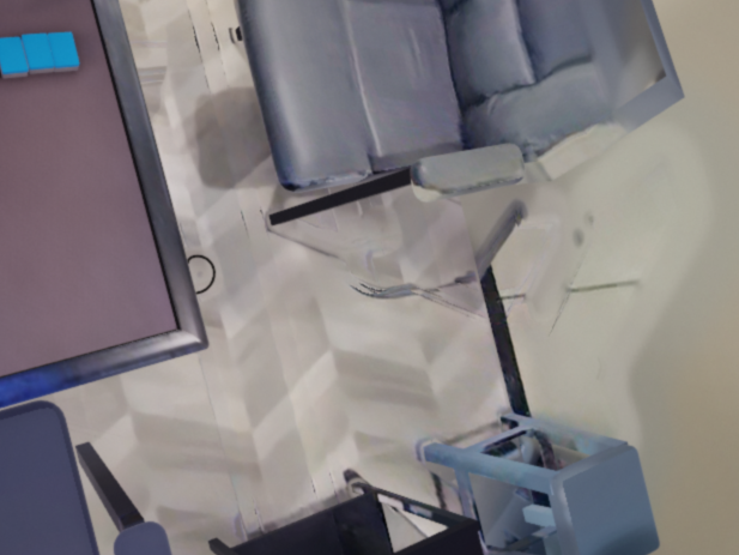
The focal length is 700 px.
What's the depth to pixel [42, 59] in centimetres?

102.6

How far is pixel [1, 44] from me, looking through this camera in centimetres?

100.0

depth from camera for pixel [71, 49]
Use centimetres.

104.8

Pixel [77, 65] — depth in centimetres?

105.4

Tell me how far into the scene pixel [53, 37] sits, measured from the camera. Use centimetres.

103.7

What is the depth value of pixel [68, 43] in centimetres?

104.7

